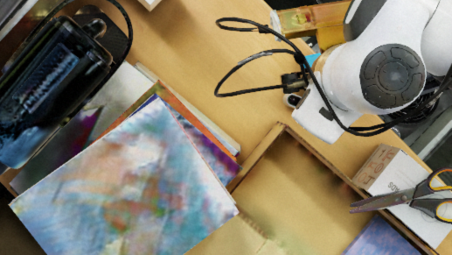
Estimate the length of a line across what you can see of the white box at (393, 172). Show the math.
True size ~ 7.7 cm
Opposite edges: (375, 195), (408, 155)
Apparent size = sqrt((408 - 375)**2 + (195 - 155)**2) = 52 px
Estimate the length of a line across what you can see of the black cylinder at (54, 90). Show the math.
True size ~ 11.8 cm
Opposite edges: (14, 52), (78, 112)
Apparent size = sqrt((78 - 14)**2 + (112 - 52)**2) = 88 px
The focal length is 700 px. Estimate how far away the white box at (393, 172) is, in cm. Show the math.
Depth = focal length * true size / apparent size = 700 * 7.7 / 52 = 103.7 cm
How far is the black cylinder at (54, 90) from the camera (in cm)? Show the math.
Depth = focal length * true size / apparent size = 700 * 11.8 / 88 = 93.9 cm
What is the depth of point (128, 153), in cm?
88.3
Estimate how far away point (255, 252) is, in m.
1.12
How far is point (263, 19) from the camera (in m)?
1.14
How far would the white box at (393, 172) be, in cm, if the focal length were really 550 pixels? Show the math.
Depth = focal length * true size / apparent size = 550 * 7.7 / 52 = 81.4 cm
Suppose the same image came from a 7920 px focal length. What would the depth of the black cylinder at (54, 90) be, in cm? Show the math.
Depth = focal length * true size / apparent size = 7920 * 11.8 / 88 = 1062.0 cm
